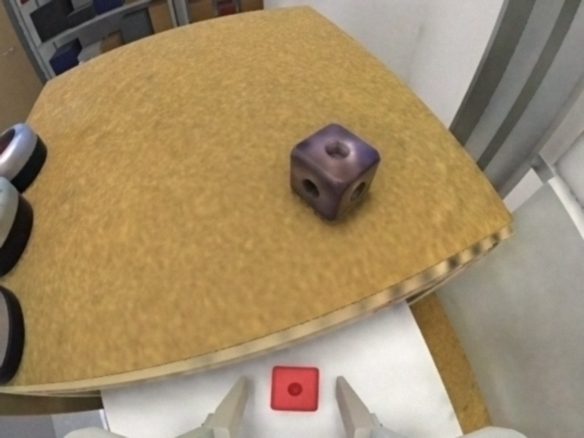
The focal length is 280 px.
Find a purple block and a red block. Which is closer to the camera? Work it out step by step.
Purple block: pixel (335, 169), depth ≈ 12.4 cm
Red block: pixel (303, 389), depth ≈ 16.9 cm
Compare the depths: 12.4 < 16.9
Closer to the camera: purple block
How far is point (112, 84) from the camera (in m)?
0.234
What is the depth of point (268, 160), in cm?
17.2
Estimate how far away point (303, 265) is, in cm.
13.8
